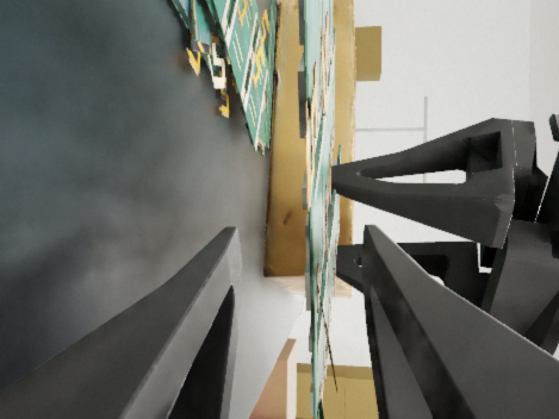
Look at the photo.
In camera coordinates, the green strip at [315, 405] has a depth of 14.9cm.
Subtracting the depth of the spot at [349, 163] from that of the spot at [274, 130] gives 27.8cm.
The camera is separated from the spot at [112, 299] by 17.7cm.
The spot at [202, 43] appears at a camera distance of 25.3cm.
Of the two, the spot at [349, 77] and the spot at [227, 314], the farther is the spot at [349, 77].
